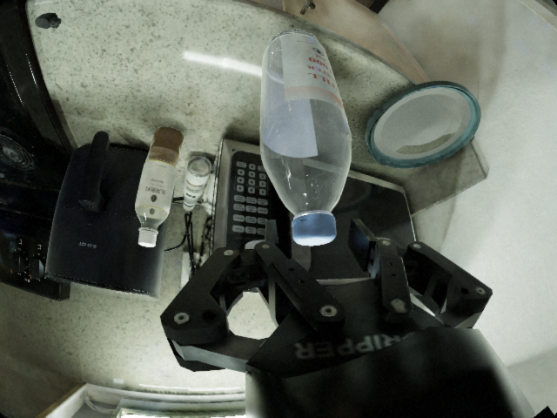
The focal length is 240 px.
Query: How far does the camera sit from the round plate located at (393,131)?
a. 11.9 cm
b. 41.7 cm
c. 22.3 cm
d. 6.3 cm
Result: b.
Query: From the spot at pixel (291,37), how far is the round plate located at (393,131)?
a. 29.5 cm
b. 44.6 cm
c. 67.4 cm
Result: a.
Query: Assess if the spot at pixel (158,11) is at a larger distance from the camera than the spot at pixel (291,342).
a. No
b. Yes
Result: b.
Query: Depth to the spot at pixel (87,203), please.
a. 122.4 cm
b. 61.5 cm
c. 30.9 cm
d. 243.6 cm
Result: c.
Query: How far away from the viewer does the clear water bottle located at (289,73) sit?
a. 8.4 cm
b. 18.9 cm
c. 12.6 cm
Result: b.
